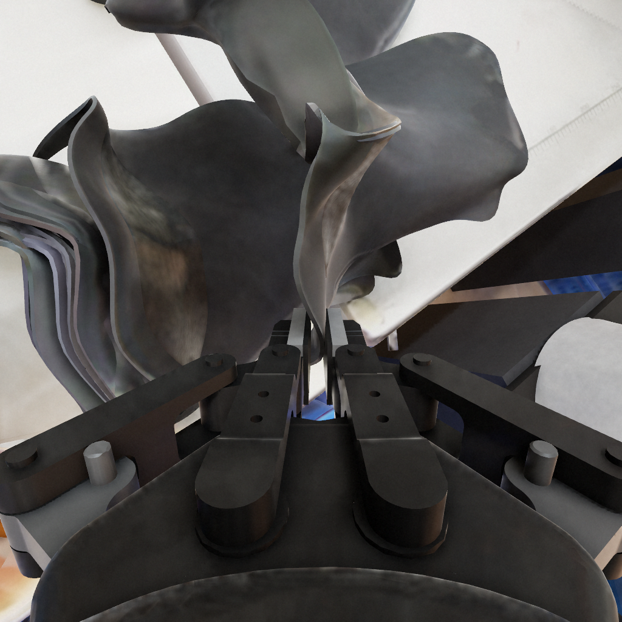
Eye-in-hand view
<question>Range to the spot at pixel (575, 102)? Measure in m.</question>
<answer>0.375 metres.</answer>
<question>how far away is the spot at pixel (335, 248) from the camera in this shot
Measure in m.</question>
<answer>0.165 metres.</answer>
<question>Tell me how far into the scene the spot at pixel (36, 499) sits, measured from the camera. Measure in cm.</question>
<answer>7.3 centimetres.</answer>
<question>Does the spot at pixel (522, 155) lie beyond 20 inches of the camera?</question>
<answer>No.</answer>
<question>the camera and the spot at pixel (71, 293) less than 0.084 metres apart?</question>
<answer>No.</answer>
